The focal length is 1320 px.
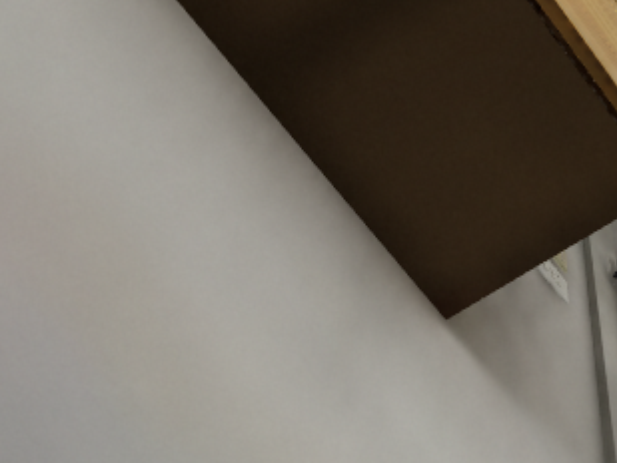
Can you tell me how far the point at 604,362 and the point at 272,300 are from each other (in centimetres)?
95.7

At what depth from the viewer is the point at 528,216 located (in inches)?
63.38

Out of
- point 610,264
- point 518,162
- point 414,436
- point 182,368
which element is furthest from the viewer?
point 610,264

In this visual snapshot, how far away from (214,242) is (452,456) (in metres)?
0.401

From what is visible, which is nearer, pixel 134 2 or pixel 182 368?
pixel 182 368

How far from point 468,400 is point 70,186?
26.21 inches

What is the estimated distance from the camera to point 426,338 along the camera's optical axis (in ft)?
5.291

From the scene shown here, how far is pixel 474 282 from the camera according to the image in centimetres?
166.5

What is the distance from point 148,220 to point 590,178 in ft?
1.978

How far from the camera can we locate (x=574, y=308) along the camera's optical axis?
2.214m

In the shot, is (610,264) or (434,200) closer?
(434,200)

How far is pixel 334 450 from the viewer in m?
1.276

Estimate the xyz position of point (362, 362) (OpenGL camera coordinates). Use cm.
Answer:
(5.9, -14.2, -143.0)

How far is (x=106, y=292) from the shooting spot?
110.5 cm

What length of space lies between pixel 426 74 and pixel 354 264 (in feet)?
0.783

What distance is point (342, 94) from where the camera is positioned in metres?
1.566

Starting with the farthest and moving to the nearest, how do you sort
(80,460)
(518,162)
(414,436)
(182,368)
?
(518,162) > (414,436) > (182,368) > (80,460)

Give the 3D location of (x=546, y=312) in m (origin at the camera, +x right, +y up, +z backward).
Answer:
(0.377, -0.129, -2.072)

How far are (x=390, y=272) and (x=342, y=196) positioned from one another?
0.111 meters

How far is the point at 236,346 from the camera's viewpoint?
1.230 meters

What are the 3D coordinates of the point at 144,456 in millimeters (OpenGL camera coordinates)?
(-126, -174, -1028)

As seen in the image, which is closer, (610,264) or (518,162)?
(518,162)

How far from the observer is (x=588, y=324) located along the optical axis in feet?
7.326
